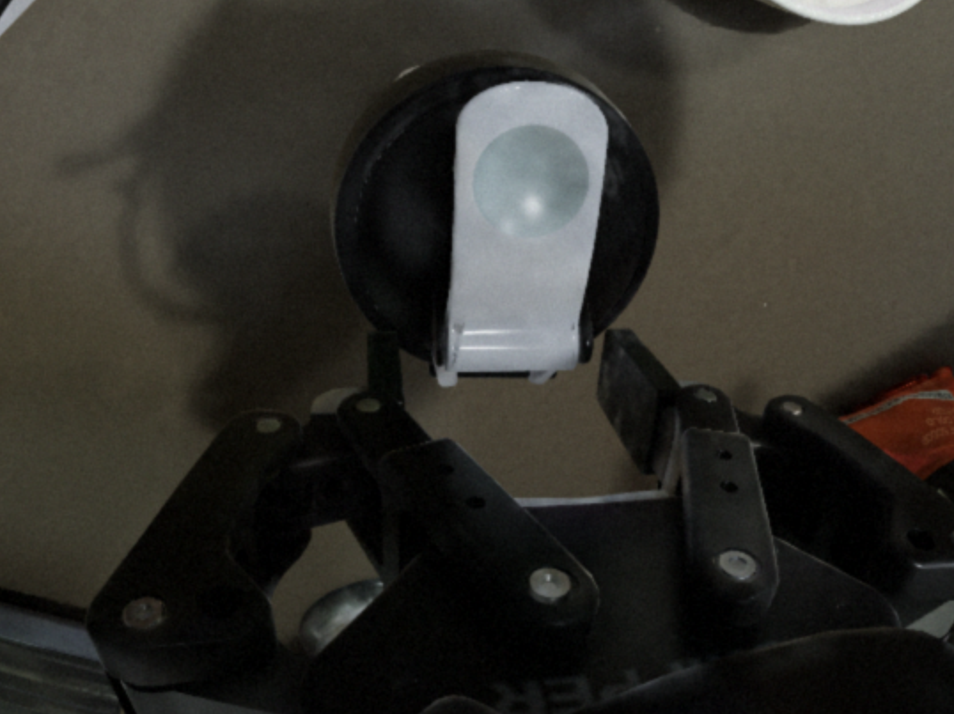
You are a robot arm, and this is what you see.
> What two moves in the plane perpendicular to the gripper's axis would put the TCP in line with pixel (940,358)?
38.6cm to the right, then 8.6cm down
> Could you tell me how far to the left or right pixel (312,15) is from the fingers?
5.9cm to the left
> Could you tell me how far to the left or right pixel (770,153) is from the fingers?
17.8cm to the right
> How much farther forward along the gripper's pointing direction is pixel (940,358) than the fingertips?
17.3cm
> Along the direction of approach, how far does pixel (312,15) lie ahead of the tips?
15.4cm
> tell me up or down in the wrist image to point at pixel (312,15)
up
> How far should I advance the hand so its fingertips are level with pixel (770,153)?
15.8cm
